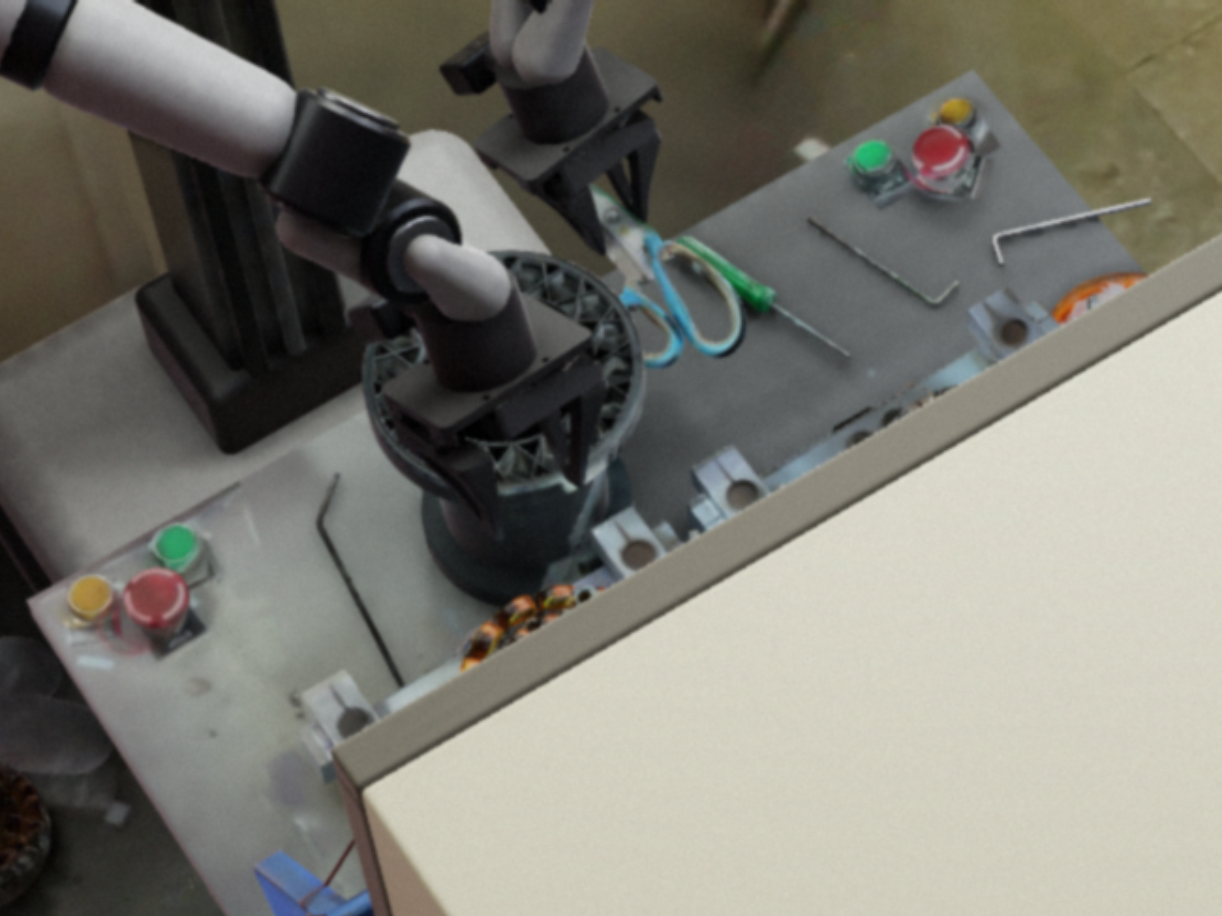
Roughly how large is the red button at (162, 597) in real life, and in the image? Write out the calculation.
Physical size ≈ 4.0 cm
Edge pixels: (122, 597), (189, 597)
Size in pixels = 189 − 122 = 67 px
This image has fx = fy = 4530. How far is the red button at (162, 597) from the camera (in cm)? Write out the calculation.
Distance = focal length × physical size / size in pixels = 4530 × 4.0 / 67 = 270.4 cm
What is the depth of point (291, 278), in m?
3.384
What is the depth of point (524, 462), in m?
2.582
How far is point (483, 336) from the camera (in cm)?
236.9
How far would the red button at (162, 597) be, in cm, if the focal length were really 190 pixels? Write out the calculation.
Distance = focal length × physical size / size in pixels = 190 × 4.0 / 67 = 11.3 cm
